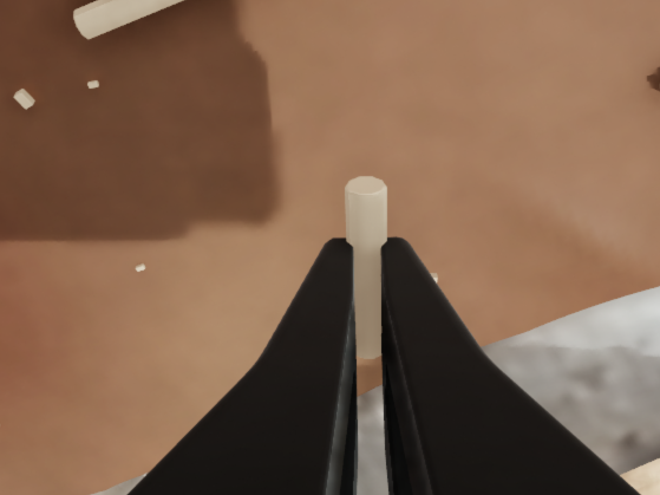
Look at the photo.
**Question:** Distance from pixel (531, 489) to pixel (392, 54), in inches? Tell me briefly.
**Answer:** Best guess: 3.5 inches.

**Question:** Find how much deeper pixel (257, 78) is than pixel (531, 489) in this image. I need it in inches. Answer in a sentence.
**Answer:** That's about 3.1 inches.

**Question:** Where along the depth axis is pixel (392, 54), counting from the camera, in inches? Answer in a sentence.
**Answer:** That's 5.5 inches.

